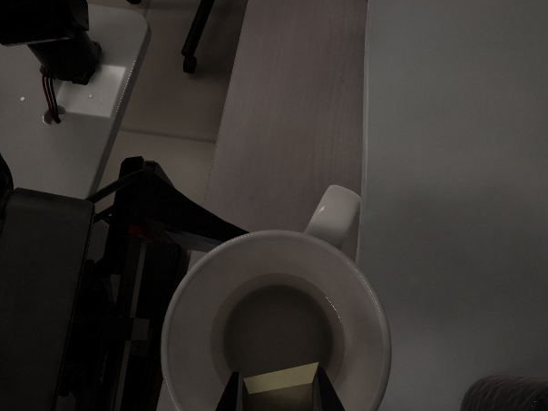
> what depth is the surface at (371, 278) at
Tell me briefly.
Looks like 378 mm.
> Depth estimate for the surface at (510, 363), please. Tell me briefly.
Close to 354 mm.
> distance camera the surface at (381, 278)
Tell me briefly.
378 mm.
